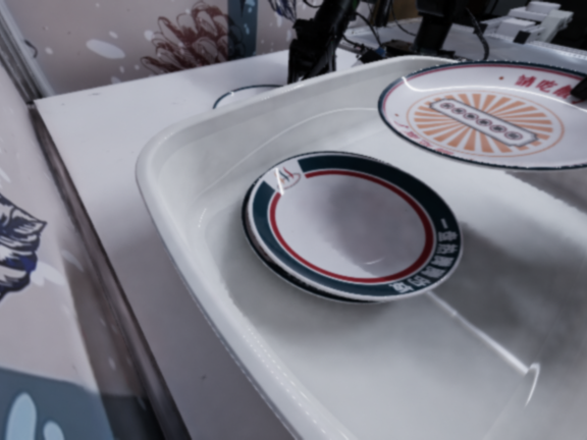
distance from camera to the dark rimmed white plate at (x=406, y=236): 247 millimeters
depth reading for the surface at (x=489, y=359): 206 millimeters
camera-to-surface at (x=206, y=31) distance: 581 millimeters
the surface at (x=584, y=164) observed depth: 190 millimeters
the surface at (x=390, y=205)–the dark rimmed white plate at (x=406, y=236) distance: 41 millimeters
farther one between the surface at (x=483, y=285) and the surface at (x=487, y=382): The surface at (x=483, y=285)
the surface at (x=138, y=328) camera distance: 205 millimeters
